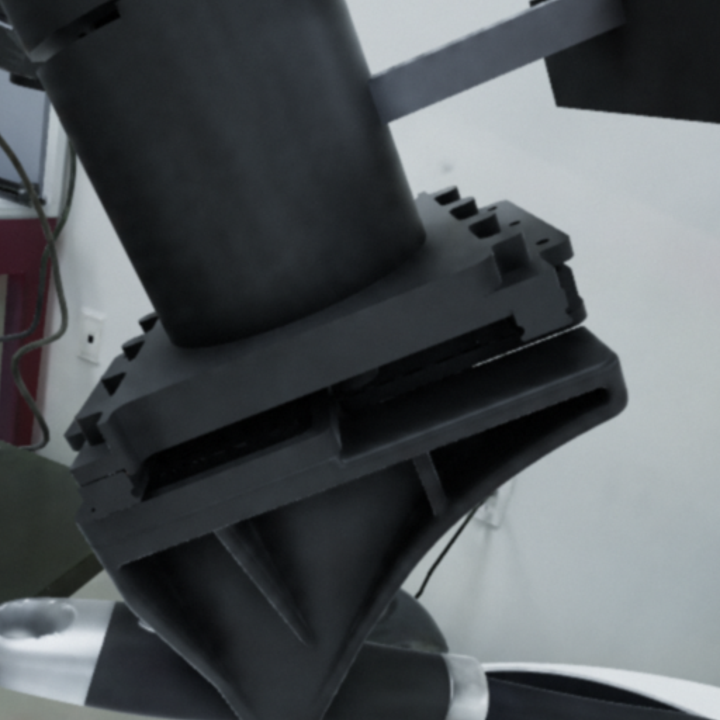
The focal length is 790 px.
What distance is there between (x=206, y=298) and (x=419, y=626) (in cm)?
24.2

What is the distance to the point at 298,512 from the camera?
0.517 ft

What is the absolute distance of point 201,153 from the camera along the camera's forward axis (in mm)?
128

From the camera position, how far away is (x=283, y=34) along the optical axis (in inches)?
5.04

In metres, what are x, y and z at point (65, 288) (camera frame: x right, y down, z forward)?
(-0.662, -0.153, 1.755)

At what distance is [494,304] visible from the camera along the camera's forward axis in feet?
0.43

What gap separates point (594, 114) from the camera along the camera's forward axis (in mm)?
1271

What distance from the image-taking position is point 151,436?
0.13 meters

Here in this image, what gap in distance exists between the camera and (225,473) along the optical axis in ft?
0.44

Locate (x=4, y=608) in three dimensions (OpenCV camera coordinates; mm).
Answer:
(-88, 62, 188)

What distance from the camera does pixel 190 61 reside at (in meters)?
0.12

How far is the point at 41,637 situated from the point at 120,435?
0.265 feet

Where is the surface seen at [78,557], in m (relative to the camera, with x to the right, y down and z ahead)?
(-0.148, 0.104, 0.400)

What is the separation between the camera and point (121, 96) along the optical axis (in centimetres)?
12.7
